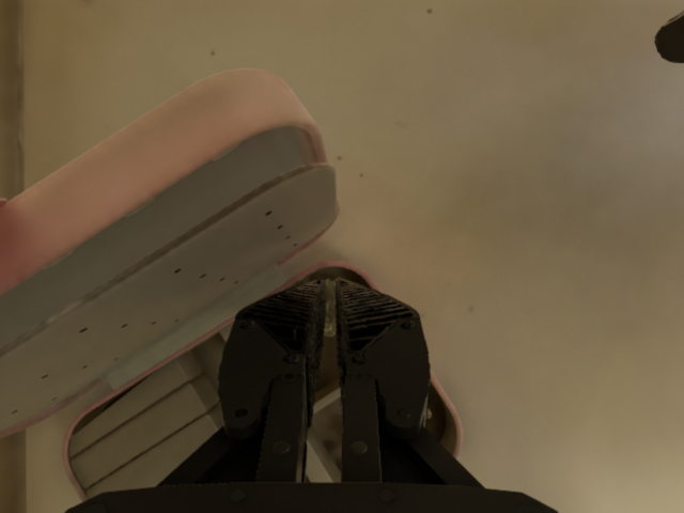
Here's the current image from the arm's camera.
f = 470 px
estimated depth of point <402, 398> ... 11.8 cm
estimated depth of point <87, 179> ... 10.1 cm
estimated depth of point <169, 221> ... 14.9 cm
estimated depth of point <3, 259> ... 9.9 cm
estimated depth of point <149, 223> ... 14.3 cm
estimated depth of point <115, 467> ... 20.8 cm
